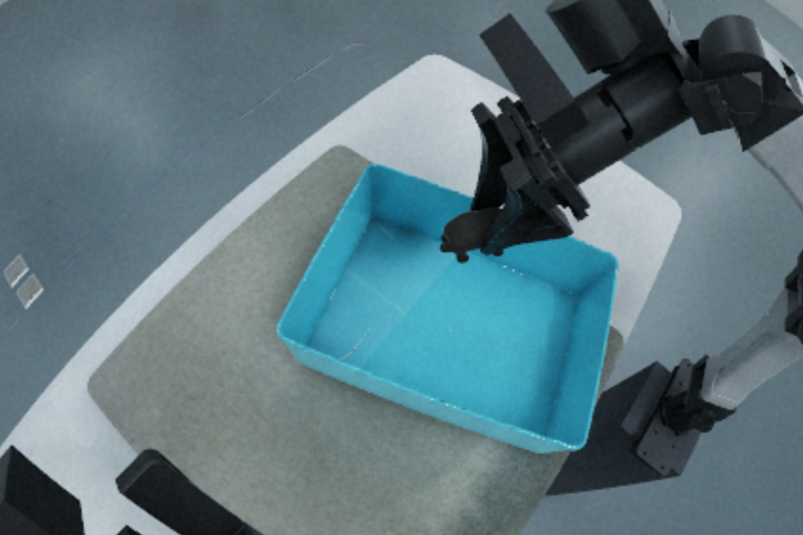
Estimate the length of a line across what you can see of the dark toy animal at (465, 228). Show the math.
Physical size ≈ 3.4 cm
Edge pixels: (450, 220), (485, 238)
Size in the image = √((485 - 450)² + (238 - 220)²) = 39 px
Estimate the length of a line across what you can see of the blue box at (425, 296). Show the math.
Physical size ≈ 32.8 cm
Edge pixels: (315, 253), (602, 366)
Size in the image = √((602 - 315)² + (366 - 253)²) = 308 px
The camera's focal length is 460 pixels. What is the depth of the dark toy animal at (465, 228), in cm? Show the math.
Distance = focal length × physical size / size in the image = 460 × 3.4 / 39 = 40.1 cm
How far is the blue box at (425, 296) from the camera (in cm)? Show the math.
Distance = focal length × physical size / size in the image = 460 × 32.8 / 308 = 49.0 cm
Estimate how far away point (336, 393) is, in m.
0.50
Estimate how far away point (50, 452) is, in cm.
40.0
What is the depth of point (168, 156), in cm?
148.2
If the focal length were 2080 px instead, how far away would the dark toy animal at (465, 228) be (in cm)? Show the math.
Distance = focal length × physical size / size in the image = 2080 × 3.4 / 39 = 181.3 cm
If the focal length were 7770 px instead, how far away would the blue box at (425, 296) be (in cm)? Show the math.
Distance = focal length × physical size / size in the image = 7770 × 32.8 / 308 = 827.5 cm
